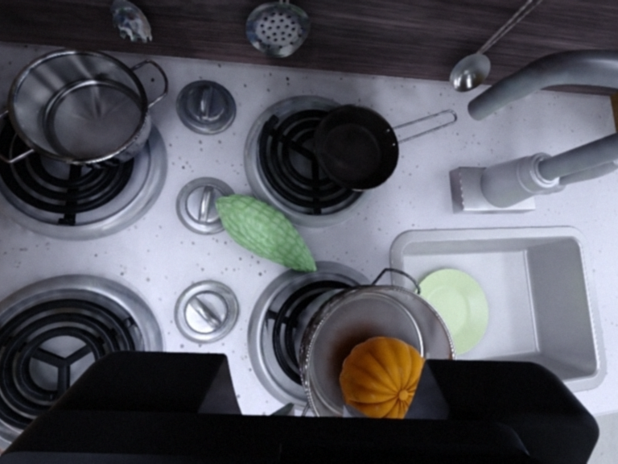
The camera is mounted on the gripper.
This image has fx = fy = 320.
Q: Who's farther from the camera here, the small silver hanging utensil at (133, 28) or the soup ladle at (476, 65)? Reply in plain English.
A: My answer is the soup ladle.
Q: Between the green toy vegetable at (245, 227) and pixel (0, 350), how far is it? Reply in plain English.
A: About 0.189m.
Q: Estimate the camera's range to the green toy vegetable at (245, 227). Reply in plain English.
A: Looks like 0.248m.
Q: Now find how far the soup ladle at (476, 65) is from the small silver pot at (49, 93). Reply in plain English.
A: Roughly 0.358m.
